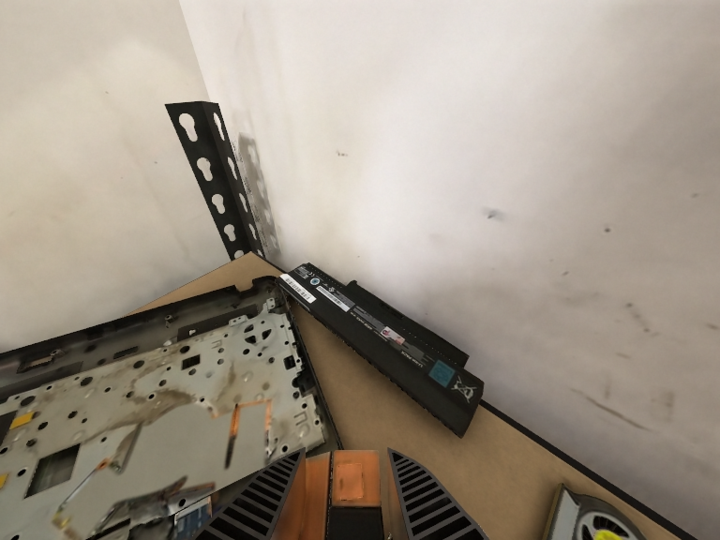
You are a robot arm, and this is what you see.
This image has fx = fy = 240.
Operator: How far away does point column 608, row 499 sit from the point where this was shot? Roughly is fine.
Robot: 0.14 m.
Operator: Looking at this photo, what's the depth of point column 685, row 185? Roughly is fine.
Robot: 0.09 m.
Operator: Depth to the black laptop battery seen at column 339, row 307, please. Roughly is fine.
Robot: 0.23 m.
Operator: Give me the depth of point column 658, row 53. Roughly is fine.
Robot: 0.08 m.
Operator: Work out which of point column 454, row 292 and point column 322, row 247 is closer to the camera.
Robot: Point column 454, row 292.
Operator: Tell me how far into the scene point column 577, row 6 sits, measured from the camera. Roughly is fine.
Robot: 0.09 m.
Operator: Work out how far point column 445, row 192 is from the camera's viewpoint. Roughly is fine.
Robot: 0.15 m.
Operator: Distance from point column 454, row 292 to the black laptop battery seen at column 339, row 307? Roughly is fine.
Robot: 0.10 m.
